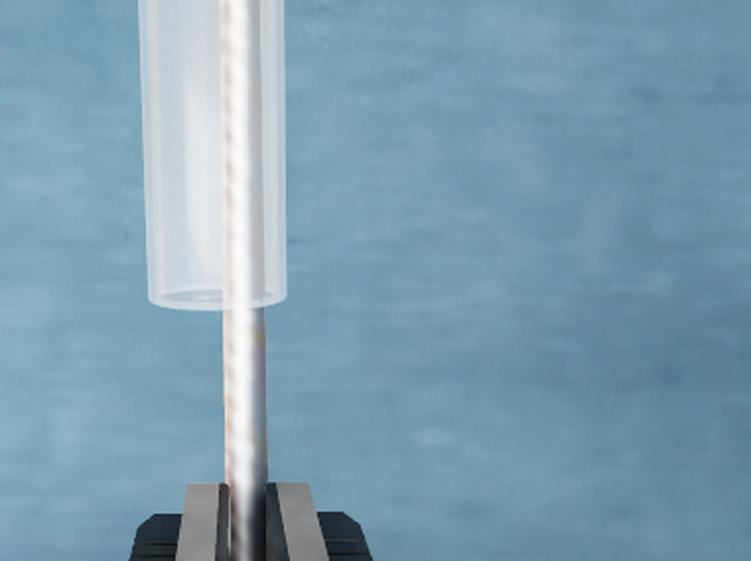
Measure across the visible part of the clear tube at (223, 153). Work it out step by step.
Real size ~ 2.0 cm
Edge pixels: (144, 156), (285, 152)
Size in the image = sqrt((285 - 144)**2 + (156 - 152)**2) = 141 px
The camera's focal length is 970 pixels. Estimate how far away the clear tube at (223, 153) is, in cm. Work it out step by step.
Distance from the camera = focal length * real size / size in the image = 970 * 2.0 / 141 = 13.8 cm
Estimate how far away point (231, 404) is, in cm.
14.5
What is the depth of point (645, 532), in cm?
28.7
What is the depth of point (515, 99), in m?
0.26
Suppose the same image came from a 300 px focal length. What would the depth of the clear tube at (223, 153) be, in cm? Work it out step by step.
Distance from the camera = focal length * real size / size in the image = 300 * 2.0 / 141 = 4.3 cm
